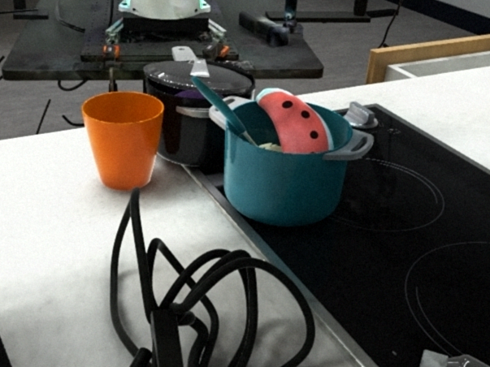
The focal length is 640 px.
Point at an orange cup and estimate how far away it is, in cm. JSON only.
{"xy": [118, 127], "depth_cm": 57.5}
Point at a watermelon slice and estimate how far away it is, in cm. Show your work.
Pixel: (298, 126)
Opposite edges: (276, 130), (314, 111)
Size in pixels = sqrt((314 - 276)^2 + (130 - 111)^2) = 42 px
Physical size: about 4.0 cm
Depth = focal length * physical size / size in pixels = 640 * 4.0 / 42 = 61.0 cm
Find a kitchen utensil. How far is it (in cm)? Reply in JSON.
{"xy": [240, 127], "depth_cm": 55.7}
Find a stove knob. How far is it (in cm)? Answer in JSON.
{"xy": [362, 115], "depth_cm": 75.9}
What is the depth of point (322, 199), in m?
0.55
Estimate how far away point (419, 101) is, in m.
0.85
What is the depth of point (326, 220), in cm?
58.2
